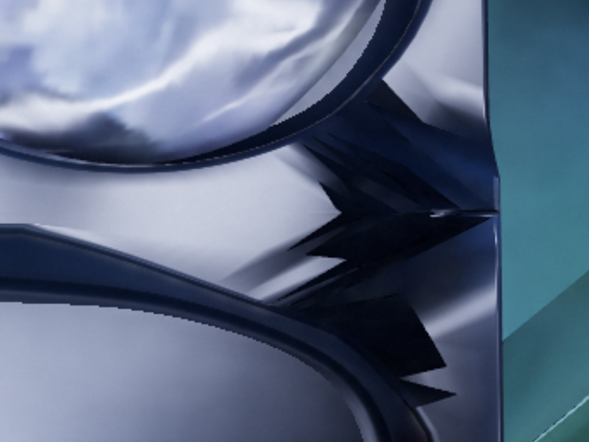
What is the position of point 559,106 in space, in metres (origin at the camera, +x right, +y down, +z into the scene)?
(0.084, -0.036, 0.364)

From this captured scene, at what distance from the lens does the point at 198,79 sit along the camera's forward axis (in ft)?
0.62

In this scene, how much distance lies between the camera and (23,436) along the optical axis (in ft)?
0.72

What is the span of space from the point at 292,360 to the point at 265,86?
54mm

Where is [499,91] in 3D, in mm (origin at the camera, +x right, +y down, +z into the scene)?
(65, -41, 366)

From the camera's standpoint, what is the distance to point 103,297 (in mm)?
218

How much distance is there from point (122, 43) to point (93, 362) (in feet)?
0.20

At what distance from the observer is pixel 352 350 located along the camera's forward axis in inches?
6.51

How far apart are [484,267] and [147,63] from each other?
0.234 feet

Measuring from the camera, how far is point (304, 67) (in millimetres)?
192

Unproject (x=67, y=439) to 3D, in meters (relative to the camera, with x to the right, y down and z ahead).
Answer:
(-0.041, 0.040, 0.219)

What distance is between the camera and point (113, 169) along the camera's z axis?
0.559ft

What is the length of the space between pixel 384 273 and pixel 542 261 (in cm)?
22.2

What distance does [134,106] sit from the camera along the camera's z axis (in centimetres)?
18.9

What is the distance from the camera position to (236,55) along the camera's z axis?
18.9cm

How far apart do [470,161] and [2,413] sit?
113 millimetres

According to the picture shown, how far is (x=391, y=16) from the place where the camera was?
0.635ft

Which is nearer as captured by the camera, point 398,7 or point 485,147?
point 485,147
